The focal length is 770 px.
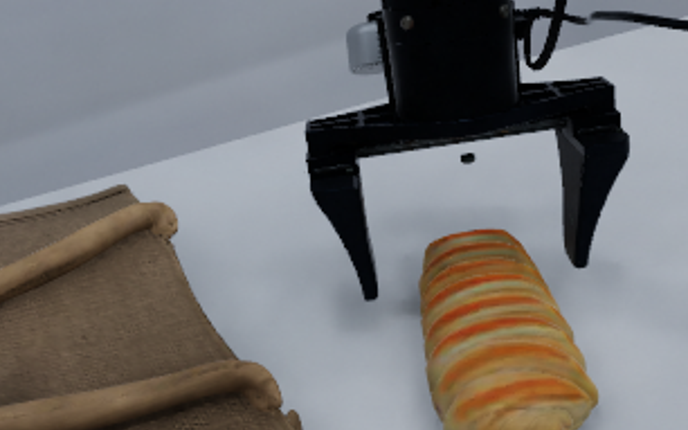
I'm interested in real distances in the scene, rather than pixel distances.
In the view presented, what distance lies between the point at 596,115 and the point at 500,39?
2.46 inches

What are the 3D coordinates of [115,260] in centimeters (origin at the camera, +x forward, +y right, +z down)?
(41.6, -12.1, 2.4)

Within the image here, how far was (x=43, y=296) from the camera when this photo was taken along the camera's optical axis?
15.33 inches

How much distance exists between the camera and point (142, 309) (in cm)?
38.0

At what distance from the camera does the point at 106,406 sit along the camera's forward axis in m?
0.303

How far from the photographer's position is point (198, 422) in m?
0.309

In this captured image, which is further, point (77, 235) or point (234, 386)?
point (77, 235)

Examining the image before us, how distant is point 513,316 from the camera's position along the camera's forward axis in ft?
1.081

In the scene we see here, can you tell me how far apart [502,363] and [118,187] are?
307 millimetres

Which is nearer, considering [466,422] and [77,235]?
[466,422]

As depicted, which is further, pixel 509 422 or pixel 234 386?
pixel 234 386

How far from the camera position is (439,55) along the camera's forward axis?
32.8cm

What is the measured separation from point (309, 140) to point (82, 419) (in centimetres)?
15.4

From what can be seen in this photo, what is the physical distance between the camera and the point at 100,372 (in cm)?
34.1

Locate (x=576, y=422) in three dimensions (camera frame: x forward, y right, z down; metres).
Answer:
(0.301, 0.094, 0.084)

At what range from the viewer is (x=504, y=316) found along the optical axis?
331 mm

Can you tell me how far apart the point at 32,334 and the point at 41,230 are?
0.120 m
